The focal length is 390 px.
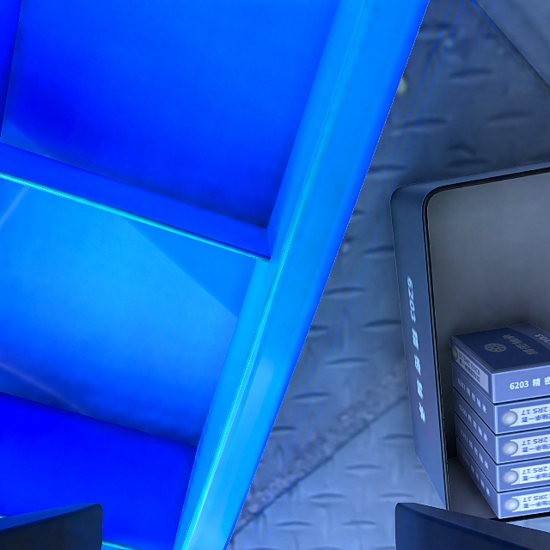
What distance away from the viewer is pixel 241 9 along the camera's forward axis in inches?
7.11

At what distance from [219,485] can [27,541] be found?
0.246ft

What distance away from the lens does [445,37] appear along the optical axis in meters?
0.188

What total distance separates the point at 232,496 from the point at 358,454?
13.8 cm

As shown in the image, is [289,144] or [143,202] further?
[289,144]

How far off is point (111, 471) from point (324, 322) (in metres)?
0.135

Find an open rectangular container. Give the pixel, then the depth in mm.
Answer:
(447, 279), 214 mm

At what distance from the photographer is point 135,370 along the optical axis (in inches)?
8.81

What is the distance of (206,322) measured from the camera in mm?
217

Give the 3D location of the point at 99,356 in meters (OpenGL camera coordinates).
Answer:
(-0.099, -0.046, -0.221)

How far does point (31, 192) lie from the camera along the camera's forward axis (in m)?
0.200

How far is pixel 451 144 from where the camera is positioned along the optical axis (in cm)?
20.0

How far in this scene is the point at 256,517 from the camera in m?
0.254

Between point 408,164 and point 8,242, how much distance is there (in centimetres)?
21.3

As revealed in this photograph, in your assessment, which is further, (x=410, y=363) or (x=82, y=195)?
(x=410, y=363)

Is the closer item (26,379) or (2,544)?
(2,544)

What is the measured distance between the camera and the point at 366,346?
0.742ft

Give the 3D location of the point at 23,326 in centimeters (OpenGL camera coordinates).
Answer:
(-13.9, -2.8, -21.7)
